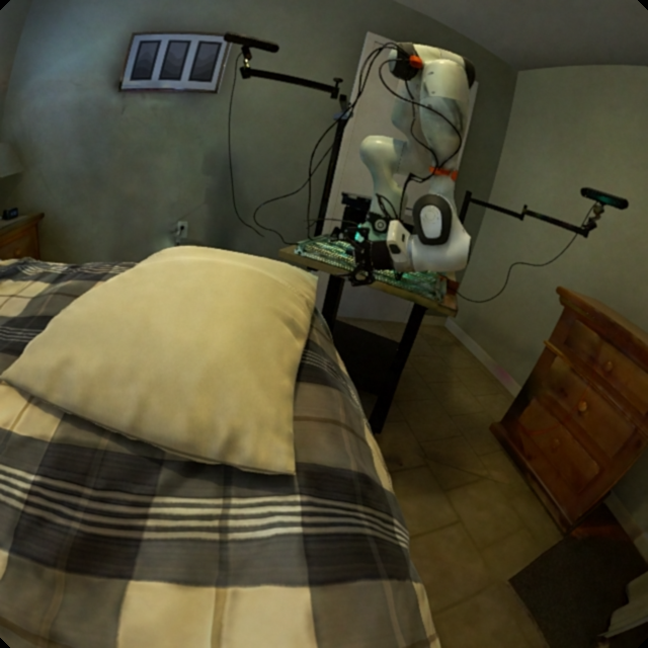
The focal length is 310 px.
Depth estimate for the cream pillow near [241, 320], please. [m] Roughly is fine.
0.40
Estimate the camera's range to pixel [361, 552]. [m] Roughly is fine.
0.24
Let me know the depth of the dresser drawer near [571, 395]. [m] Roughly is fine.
1.02
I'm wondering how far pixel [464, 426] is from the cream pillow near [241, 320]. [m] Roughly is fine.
1.51
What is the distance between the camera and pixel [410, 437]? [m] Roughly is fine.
1.37
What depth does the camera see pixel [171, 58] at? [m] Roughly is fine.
1.21
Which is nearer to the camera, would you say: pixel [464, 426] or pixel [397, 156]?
pixel [397, 156]
